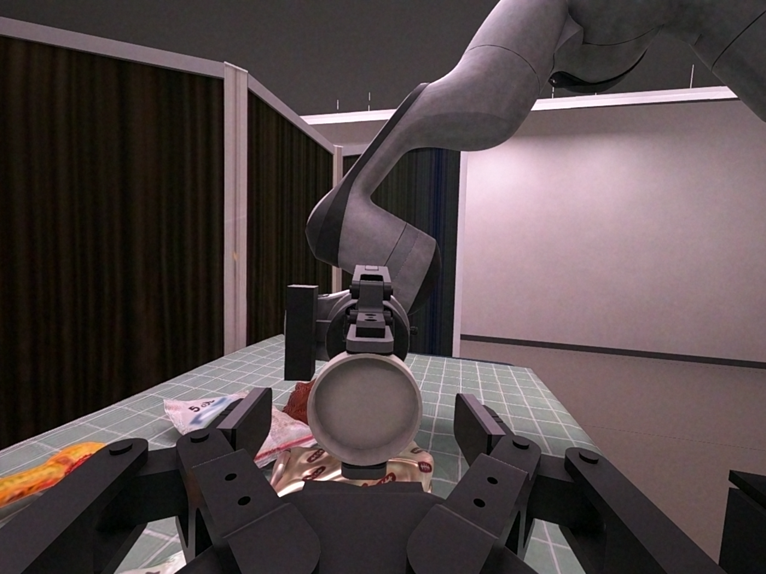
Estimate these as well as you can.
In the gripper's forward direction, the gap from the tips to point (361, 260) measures 22.2 centimeters.
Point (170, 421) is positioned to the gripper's left.
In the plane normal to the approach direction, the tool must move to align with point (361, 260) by 0.6 centimeters to the left and 7.5 centimeters up.
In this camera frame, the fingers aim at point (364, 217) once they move up.
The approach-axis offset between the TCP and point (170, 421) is 28.3 centimeters.
